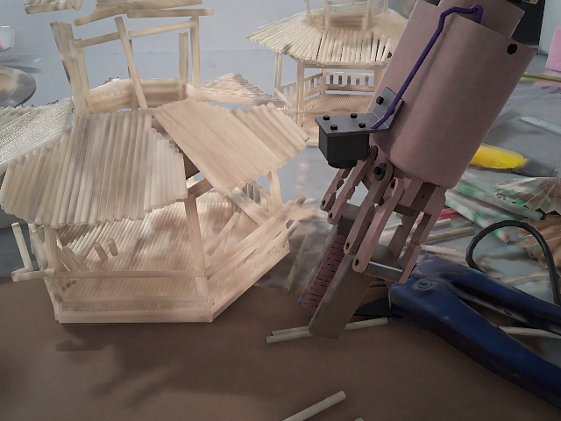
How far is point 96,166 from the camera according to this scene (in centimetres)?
39.0

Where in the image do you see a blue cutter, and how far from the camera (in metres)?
[444, 318], 0.396 metres

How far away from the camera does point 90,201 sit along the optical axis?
1.239 feet

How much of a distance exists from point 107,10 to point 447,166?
21.4cm

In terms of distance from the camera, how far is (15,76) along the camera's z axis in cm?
62.7

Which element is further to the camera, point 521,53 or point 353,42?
point 353,42

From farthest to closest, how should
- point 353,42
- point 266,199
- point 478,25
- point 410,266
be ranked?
1. point 353,42
2. point 266,199
3. point 410,266
4. point 478,25

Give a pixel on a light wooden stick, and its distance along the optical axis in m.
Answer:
(330, 403), 0.351 m

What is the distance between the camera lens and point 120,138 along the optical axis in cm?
39.6

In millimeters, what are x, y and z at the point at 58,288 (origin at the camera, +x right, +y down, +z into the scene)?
(-149, 53, 418)

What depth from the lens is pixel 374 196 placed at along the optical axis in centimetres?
34.8

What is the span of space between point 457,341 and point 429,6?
0.20 meters

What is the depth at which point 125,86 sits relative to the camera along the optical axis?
19.02 inches

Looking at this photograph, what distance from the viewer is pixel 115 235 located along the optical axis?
20.14 inches

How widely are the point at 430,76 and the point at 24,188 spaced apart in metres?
0.24

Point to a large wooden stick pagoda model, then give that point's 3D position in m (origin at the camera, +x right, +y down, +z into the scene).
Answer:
[118,234], at (-0.133, 0.020, 0.513)

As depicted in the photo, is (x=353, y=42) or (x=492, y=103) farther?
(x=353, y=42)

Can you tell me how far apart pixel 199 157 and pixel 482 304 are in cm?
21.2

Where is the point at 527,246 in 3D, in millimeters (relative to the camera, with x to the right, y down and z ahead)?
(195, 29, 492)

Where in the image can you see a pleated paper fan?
(543,187)

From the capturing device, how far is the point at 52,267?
413mm
